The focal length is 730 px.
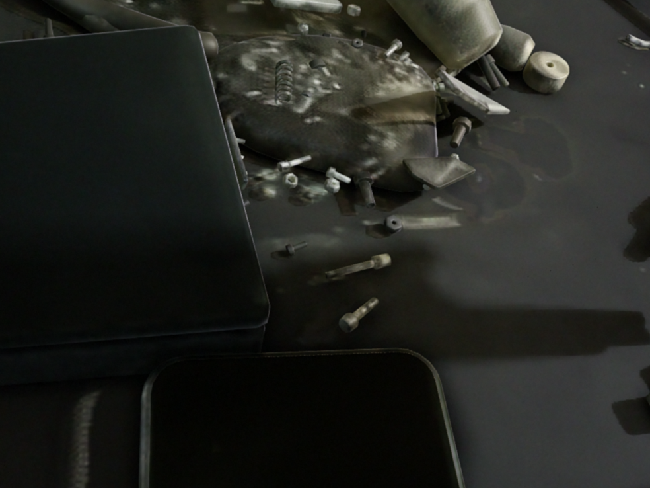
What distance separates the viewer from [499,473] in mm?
202

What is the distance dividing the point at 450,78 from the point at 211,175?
90 millimetres

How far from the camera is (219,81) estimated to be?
257 mm

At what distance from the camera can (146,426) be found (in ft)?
0.579

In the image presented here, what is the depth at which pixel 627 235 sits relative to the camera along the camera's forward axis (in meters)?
0.263

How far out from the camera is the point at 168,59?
0.237 meters

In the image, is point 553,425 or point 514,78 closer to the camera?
point 553,425

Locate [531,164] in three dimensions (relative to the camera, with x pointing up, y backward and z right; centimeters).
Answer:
(3.0, -27.7, 7.8)

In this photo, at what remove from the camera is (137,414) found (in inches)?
7.70

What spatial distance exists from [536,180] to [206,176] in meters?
0.129

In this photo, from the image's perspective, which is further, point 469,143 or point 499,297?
point 469,143

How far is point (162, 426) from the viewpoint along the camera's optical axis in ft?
0.579

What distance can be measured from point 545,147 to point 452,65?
4.8cm

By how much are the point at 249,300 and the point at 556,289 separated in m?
0.111

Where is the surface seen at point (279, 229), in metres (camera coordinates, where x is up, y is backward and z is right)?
(0.005, -0.240, -0.015)

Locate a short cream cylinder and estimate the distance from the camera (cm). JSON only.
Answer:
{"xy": [545, 68], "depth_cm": 29.8}

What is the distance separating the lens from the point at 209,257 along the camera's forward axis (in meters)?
0.194

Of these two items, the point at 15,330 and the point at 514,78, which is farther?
the point at 514,78
